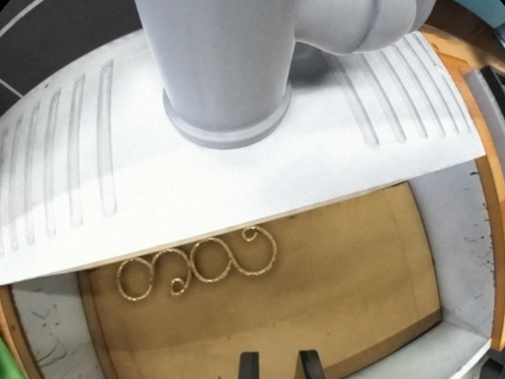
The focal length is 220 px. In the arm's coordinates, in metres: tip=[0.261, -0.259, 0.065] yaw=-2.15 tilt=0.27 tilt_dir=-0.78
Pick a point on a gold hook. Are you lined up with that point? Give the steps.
Gold hook: pixel (243, 233)
Where the gripper would land: (260, 307)
Error right in the image: about -0.013 m
Error up in the image: about 0.057 m
Image right, in the arm's axes = (cos(yaw), sin(yaw)) = (cos(-2.15), sin(-2.15)) = (-0.547, -0.837)
Image up, in the arm's axes = (-sin(yaw), cos(yaw)) = (0.837, -0.547)
Move = error right * image right + error up * image up = -0.013 * (-0.547, -0.837) + 0.057 * (0.837, -0.547) = (0.055, -0.020) m
Goal = tip + move = (0.261, -0.259) + (0.055, -0.020) = (0.316, -0.279) m
Length of the move = sqrt(0.055^2 + (-0.020)^2) = 0.059 m
Lined up (within 0.02 m)? 0.059 >= 0.02, so no
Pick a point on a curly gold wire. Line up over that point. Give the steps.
Curly gold wire: pixel (140, 298)
Where the gripper would land: (260, 307)
Error right in the image: about -0.099 m
Error up in the image: about 0.002 m
Image right, in the arm's axes = (cos(yaw), sin(yaw)) = (cos(-2.15), sin(-2.15)) = (-0.547, -0.837)
Image up, in the arm's axes = (-sin(yaw), cos(yaw)) = (0.837, -0.547)
Move = error right * image right + error up * image up = -0.099 * (-0.547, -0.837) + 0.002 * (0.837, -0.547) = (0.056, 0.082) m
Goal = tip + move = (0.261, -0.259) + (0.056, 0.082) = (0.317, -0.177) m
Length of the move = sqrt(0.056^2 + 0.082^2) = 0.099 m
Lined up already (within 0.02 m)? 0.099 >= 0.02, so no
